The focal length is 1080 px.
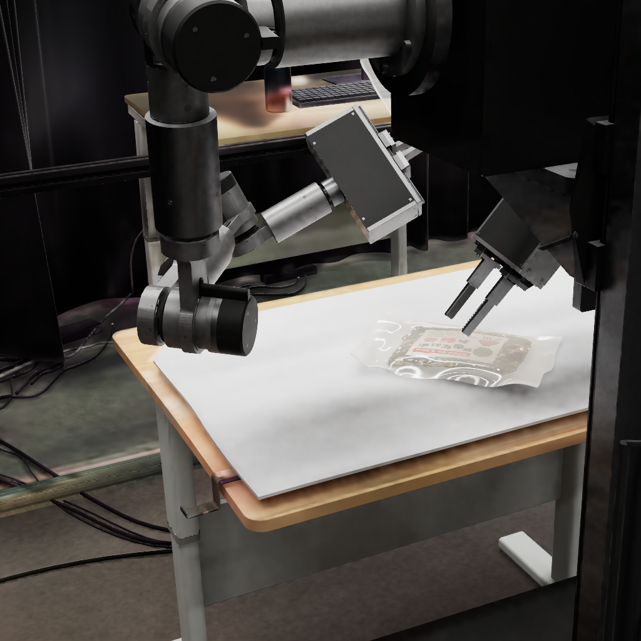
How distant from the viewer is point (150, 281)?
2.976 metres

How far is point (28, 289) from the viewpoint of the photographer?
2.957 metres

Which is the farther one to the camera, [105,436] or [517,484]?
[105,436]

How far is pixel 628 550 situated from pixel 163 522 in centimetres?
145.2

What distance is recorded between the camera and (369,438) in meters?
1.302

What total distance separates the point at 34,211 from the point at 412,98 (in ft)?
6.601

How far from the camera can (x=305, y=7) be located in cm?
89.6

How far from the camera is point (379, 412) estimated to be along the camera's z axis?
1.362 meters

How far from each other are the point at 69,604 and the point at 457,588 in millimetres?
747

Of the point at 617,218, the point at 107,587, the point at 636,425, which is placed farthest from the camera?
the point at 107,587

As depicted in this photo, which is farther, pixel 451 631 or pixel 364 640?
pixel 364 640

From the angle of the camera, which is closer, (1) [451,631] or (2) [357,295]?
(1) [451,631]

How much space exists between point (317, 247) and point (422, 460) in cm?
194.0

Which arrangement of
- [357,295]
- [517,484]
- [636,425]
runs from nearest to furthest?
[636,425], [357,295], [517,484]

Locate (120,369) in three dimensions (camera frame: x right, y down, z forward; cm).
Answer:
(-56.4, 13.7, 304.9)

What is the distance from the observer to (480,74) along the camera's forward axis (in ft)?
3.053

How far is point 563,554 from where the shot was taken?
6.549 ft

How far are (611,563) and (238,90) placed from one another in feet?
7.126

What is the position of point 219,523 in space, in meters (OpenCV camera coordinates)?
(-0.156, 0.313, 1.671)

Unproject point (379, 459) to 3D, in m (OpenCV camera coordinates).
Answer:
(0.068, 0.162, 1.255)

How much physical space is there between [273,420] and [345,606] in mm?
807

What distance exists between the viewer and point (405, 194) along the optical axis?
4.412ft

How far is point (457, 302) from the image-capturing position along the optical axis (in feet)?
4.950
